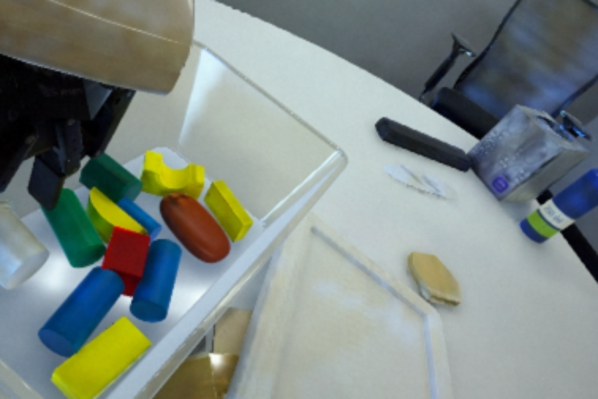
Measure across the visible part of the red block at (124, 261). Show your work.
True size ≈ 3.0 cm
Edge pixels: (104, 256), (143, 267)
Size in pixels = √((143 − 104)² + (267 − 256)²) = 41 px
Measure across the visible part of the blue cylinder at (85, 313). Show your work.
True size ≈ 2.8 cm
Edge pixels: (67, 297), (97, 324)
Size in pixels = √((97 − 67)² + (324 − 297)²) = 40 px
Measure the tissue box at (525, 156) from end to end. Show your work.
True size ≈ 17.0 cm
Edge pixels: (490, 192), (560, 123)
Size in pixels = √((560 − 490)² + (192 − 123)²) = 98 px
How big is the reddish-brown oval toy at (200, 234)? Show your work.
True size ≈ 8.0 cm
Edge pixels: (166, 195), (222, 259)
Size in pixels = √((222 − 166)² + (259 − 195)²) = 85 px
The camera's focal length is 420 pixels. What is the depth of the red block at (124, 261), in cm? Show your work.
Depth = focal length × true size / size in pixels = 420 × 3.0 / 41 = 30.7 cm
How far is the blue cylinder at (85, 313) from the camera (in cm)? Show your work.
Depth = focal length × true size / size in pixels = 420 × 2.8 / 40 = 29.4 cm
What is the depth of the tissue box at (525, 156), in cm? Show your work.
Depth = focal length × true size / size in pixels = 420 × 17.0 / 98 = 72.9 cm
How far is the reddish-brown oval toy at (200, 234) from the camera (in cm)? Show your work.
Depth = focal length × true size / size in pixels = 420 × 8.0 / 85 = 39.5 cm
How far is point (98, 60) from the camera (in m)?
0.102
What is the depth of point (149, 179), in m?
0.406
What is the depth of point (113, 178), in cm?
36.8
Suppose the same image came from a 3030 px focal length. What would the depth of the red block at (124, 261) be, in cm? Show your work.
Depth = focal length × true size / size in pixels = 3030 × 3.0 / 41 = 221.7 cm
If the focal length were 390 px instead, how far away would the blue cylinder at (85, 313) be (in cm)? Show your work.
Depth = focal length × true size / size in pixels = 390 × 2.8 / 40 = 27.3 cm
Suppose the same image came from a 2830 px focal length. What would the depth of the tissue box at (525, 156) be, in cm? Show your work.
Depth = focal length × true size / size in pixels = 2830 × 17.0 / 98 = 490.9 cm
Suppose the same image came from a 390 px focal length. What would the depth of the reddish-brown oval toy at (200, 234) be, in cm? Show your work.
Depth = focal length × true size / size in pixels = 390 × 8.0 / 85 = 36.7 cm
